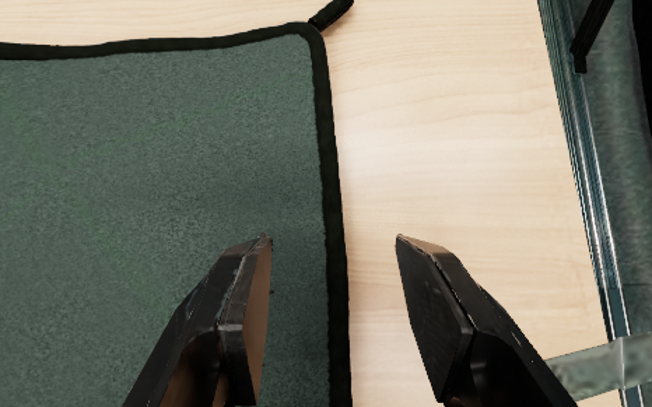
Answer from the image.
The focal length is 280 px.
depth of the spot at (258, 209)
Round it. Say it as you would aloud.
fifteen centimetres
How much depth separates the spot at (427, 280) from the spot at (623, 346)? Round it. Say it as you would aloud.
eight centimetres
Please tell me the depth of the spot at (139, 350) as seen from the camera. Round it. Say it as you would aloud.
twelve centimetres
